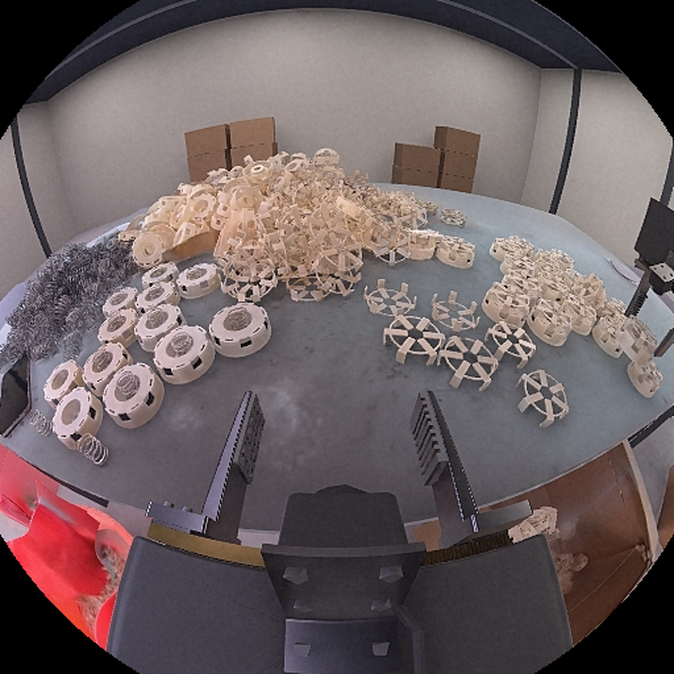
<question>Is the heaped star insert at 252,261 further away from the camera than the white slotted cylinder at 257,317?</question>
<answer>yes</answer>
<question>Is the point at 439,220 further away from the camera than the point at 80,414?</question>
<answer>yes</answer>
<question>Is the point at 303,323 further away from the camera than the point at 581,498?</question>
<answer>no</answer>
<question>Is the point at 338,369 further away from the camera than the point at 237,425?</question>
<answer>yes</answer>
